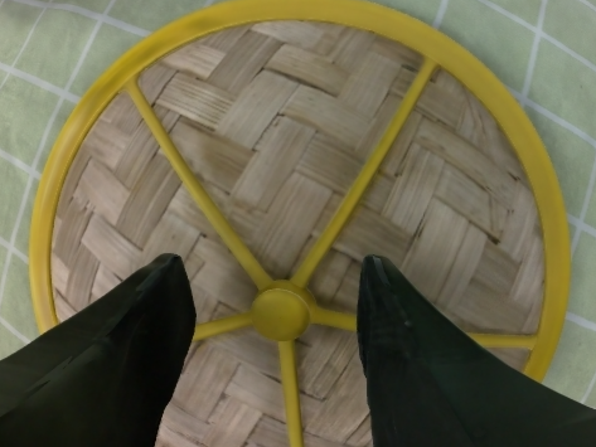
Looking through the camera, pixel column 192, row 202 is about 0.112 meters away.
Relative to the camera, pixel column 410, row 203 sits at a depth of 0.109 meters.
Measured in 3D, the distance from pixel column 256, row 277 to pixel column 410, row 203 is 0.050 meters.
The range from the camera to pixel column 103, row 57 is 0.145 meters.
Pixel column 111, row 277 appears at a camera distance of 0.116 meters.
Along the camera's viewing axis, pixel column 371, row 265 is 0.074 meters out.
